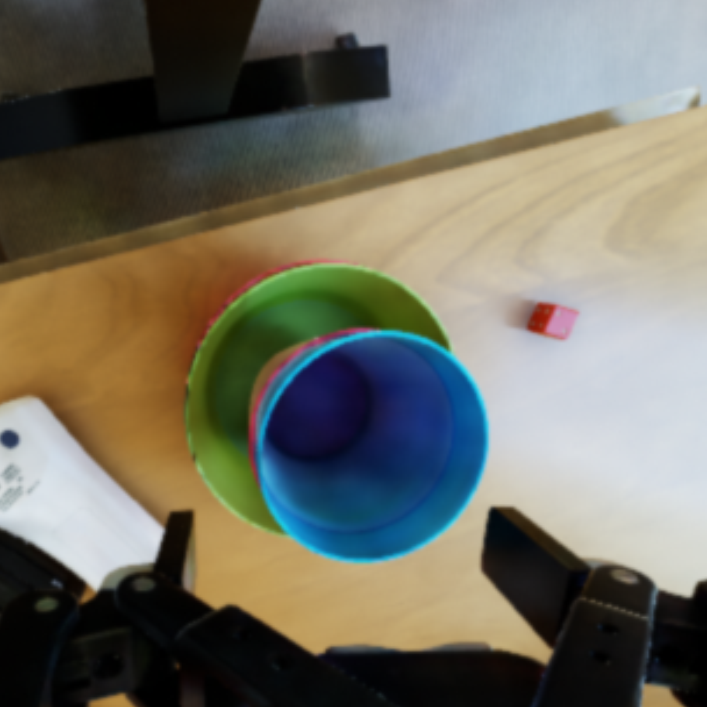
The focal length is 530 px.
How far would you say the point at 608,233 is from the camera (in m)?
0.324

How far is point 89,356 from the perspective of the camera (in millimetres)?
248

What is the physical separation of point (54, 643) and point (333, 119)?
1.040m

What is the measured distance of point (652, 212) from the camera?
1.082 feet

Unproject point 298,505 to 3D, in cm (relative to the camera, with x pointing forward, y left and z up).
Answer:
(19.8, 2.4, -6.1)

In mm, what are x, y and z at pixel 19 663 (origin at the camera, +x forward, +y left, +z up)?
(69, 54, -50)

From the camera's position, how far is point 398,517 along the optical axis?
0.654 ft

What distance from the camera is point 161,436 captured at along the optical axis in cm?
26.5

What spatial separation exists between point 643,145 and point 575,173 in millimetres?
35

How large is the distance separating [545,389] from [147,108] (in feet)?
2.395

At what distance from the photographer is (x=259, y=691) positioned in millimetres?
69

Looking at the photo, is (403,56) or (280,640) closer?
(280,640)

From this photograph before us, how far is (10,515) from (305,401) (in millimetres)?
151

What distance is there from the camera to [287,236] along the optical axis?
0.892 feet

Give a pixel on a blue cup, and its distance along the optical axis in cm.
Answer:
(333, 417), 25.3 cm

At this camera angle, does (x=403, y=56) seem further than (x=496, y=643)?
Yes

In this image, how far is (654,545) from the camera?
0.372m
